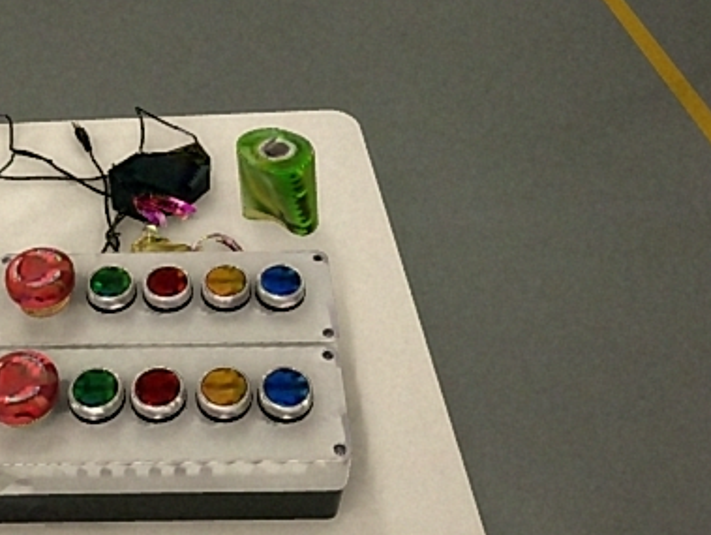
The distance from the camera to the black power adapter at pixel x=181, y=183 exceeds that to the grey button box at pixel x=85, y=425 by 7.6 inches.
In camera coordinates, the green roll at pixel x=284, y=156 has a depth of 23.4 inches.
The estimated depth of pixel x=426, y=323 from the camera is 63.6 inches.
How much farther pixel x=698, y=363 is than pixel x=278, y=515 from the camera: 45.1 inches.
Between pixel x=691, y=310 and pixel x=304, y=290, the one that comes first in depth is pixel x=304, y=290.
